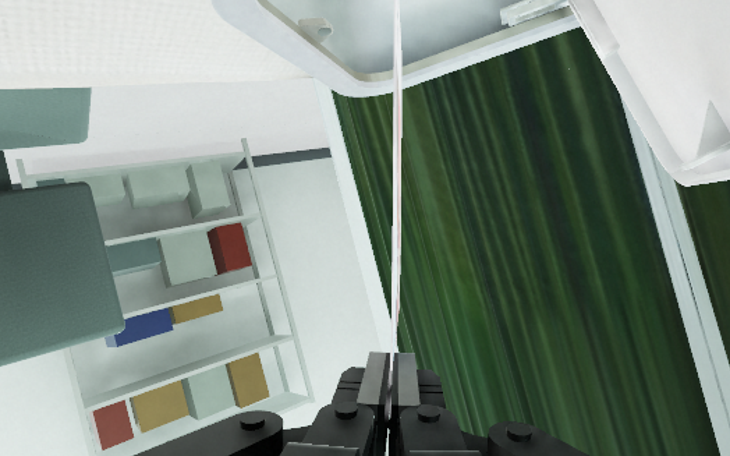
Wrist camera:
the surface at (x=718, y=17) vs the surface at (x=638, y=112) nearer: The surface at (x=718, y=17).
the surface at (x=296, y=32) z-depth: 17.0 cm.
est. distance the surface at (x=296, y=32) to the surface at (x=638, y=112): 14.5 cm.
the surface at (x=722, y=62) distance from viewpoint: 12.8 cm.
